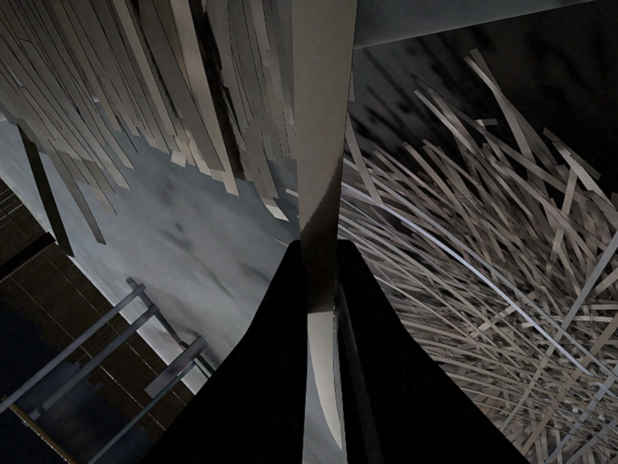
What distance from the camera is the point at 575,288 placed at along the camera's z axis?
65.0 cm

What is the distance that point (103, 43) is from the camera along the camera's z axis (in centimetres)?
24.4

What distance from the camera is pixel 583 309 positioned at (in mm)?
659

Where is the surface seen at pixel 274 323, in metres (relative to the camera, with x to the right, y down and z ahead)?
(-0.005, 0.013, 0.077)

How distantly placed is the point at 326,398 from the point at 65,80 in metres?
0.210

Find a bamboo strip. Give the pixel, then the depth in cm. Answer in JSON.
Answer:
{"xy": [314, 18], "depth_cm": 4.8}

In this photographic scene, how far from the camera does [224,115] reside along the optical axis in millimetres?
290

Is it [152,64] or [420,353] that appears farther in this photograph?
[152,64]

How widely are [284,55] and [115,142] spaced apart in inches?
5.82

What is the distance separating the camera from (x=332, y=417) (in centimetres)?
20.2

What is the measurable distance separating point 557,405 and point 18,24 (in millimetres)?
816

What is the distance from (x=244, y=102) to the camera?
27.6 cm

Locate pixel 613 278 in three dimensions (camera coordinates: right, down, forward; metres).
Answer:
(0.327, 0.050, 0.575)

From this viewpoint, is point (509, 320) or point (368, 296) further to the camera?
point (509, 320)

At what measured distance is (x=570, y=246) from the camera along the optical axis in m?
0.664

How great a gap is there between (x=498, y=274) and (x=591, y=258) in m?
0.102

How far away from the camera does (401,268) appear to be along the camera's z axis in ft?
2.540

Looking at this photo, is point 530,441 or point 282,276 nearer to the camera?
point 282,276
